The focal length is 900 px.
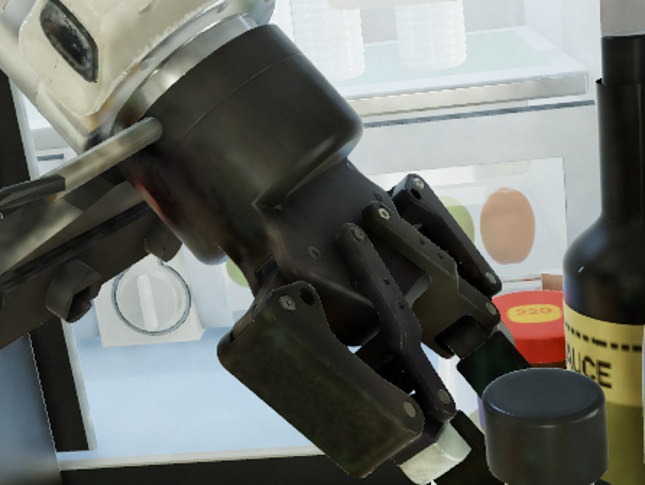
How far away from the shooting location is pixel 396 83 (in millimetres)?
793

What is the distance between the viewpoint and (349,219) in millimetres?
305

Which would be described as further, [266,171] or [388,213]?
[388,213]

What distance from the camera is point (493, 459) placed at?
0.229 meters

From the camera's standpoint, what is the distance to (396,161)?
75.4cm

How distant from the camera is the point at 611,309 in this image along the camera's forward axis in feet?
1.191

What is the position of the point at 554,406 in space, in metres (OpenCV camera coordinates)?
(0.057, 0.040, 0.222)

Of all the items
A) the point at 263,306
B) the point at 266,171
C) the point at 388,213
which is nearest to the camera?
the point at 263,306

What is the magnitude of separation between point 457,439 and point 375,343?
1.49 inches

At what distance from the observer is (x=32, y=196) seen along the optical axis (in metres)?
0.231

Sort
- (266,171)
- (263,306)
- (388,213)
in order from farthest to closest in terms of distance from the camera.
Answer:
1. (388,213)
2. (266,171)
3. (263,306)

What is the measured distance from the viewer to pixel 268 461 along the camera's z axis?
0.630 metres

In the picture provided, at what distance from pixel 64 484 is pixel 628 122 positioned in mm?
481

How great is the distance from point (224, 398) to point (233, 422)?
0.040 metres

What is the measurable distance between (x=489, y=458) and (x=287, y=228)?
91 millimetres

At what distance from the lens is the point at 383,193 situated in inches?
13.18

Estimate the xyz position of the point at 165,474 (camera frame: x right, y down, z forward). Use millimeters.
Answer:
(-111, 163, 641)

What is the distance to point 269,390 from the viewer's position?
255 mm

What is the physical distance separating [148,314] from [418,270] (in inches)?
20.66

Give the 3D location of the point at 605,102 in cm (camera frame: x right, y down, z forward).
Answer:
(11.3, -5.6, 35.6)

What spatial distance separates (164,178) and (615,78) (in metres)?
0.185

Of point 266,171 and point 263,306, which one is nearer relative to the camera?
point 263,306
